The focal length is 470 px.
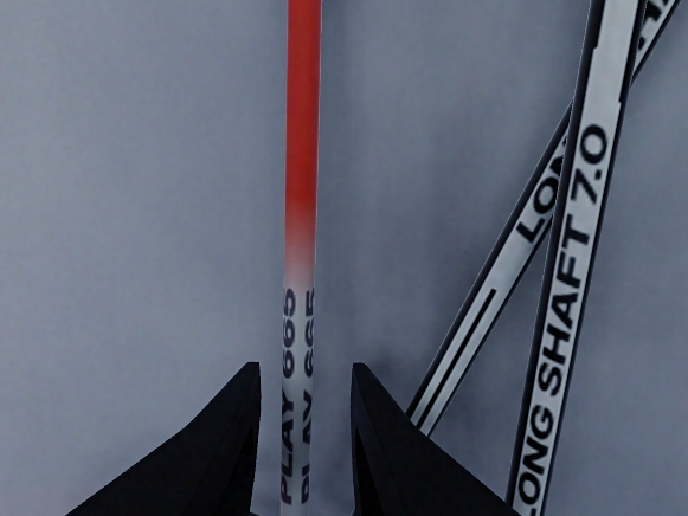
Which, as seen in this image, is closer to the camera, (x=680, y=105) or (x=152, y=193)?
(x=680, y=105)

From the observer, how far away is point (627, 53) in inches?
2.71

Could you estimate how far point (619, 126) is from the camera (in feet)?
0.24

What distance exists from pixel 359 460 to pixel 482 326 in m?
0.04

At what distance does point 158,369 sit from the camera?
0.16m

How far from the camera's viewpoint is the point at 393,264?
0.12 m

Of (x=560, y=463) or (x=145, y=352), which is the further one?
(x=145, y=352)

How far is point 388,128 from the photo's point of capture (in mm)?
116

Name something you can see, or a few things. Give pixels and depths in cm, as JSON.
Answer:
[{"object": "black racket", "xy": [531, 224], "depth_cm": 8.5}]

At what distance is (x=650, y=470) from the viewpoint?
0.375ft

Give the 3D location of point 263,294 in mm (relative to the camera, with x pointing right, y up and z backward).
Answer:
(-24, -11, -137)

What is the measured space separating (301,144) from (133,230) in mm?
81

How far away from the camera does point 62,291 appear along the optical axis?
163 millimetres

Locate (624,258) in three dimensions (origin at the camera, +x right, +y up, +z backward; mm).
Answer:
(62, 0, -106)

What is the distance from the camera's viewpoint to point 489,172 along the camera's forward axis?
111mm

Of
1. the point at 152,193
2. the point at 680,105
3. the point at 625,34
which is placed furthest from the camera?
the point at 152,193

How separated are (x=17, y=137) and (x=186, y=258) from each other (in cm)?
7.7

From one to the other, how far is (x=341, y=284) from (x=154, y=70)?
0.08 meters
